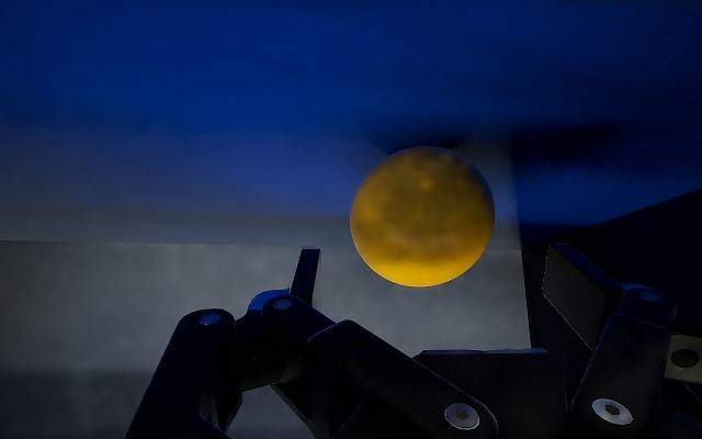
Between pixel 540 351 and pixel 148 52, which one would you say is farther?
pixel 148 52

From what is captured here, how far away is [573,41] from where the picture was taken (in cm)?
11.3

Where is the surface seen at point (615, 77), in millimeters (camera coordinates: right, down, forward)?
(83, -45, 130)

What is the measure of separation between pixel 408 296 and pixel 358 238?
25.6cm

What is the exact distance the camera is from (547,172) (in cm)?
21.2

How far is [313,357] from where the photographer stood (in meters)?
0.09

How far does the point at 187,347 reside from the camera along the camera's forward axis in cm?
9.4

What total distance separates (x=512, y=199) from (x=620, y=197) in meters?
0.06

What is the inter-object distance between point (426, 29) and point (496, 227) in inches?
9.88

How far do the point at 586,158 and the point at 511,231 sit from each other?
158 millimetres

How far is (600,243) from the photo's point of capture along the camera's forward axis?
316 millimetres

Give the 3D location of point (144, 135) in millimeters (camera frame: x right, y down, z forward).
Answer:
(-85, -35, 170)

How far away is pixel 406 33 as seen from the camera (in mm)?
110

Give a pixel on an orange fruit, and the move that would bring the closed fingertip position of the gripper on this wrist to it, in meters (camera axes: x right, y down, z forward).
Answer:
(446,215), offset (0.004, -0.016, -0.020)

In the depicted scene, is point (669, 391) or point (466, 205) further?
point (669, 391)

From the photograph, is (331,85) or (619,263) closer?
(331,85)

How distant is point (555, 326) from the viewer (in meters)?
0.37

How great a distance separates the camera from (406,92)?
13.8cm
